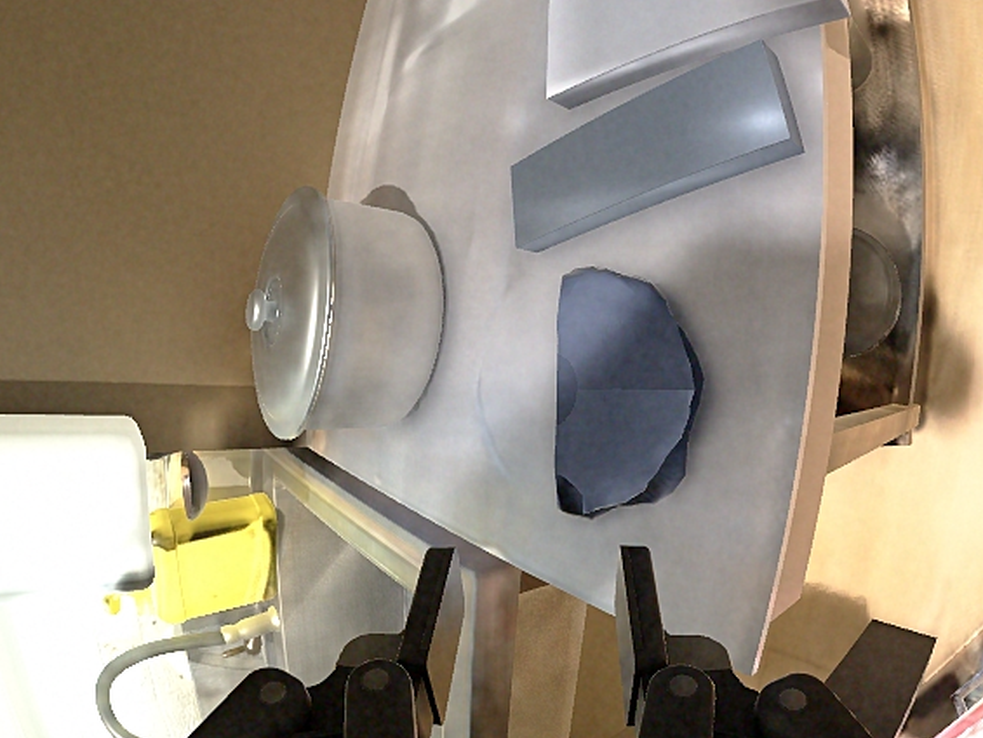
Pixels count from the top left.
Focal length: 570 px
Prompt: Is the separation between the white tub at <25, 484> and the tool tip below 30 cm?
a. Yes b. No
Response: b. No

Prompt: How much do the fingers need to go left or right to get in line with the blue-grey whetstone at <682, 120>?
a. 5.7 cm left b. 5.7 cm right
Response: b. 5.7 cm right

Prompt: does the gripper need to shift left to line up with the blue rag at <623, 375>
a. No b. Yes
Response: a. No

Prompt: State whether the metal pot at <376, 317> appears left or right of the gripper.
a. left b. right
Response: a. left

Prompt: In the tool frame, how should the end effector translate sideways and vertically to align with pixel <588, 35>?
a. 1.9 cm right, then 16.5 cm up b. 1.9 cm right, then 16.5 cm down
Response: a. 1.9 cm right, then 16.5 cm up

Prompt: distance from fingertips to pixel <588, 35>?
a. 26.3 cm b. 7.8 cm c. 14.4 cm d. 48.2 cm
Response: a. 26.3 cm

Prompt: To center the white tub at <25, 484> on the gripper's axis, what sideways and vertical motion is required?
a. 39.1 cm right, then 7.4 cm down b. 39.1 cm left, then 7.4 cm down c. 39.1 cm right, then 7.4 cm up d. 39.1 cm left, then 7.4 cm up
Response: b. 39.1 cm left, then 7.4 cm down

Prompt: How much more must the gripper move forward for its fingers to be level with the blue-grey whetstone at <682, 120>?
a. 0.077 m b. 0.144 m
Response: b. 0.144 m

